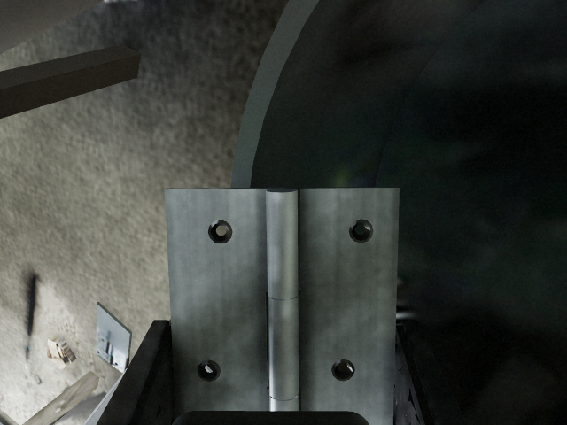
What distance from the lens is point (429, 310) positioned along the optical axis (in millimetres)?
239

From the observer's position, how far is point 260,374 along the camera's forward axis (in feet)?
0.461

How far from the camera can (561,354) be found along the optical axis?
8.72 inches

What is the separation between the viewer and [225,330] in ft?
0.454

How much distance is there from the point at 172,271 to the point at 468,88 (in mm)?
128

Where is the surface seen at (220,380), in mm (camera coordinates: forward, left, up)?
(141, 16, -43)

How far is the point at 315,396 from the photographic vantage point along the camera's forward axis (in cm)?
14.1

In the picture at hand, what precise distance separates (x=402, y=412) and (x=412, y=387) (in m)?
0.013

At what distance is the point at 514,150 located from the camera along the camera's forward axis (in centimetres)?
20.3

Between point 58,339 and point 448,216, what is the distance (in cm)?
94.2

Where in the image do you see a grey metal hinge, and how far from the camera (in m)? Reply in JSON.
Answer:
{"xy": [203, 285], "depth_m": 0.136}

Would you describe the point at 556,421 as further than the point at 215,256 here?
Yes

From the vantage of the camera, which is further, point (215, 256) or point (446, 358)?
point (446, 358)

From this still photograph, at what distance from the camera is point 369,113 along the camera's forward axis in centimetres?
20.7

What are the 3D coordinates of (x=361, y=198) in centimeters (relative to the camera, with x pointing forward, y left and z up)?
(13.2, -1.9, 0.3)

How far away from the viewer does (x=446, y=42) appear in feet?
0.637

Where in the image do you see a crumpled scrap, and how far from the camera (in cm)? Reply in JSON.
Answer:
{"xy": [60, 352], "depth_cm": 100.2}

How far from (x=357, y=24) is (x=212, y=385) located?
0.118 m

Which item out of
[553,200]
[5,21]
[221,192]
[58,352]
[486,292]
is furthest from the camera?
[58,352]
